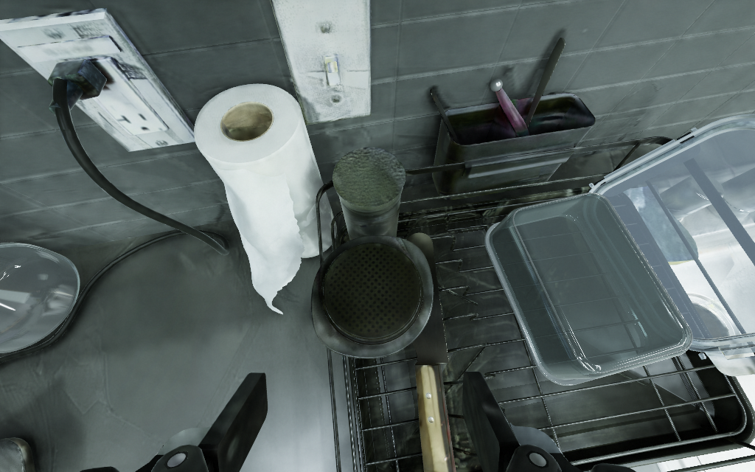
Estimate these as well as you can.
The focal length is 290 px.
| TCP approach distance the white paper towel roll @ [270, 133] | 0.101 m |
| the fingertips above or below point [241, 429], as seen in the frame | Above |
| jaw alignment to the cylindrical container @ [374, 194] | Right 0.003 m; up 0.083 m |
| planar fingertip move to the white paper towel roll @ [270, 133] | Left 0.075 m; up 0.128 m |
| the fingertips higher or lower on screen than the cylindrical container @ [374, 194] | Lower |
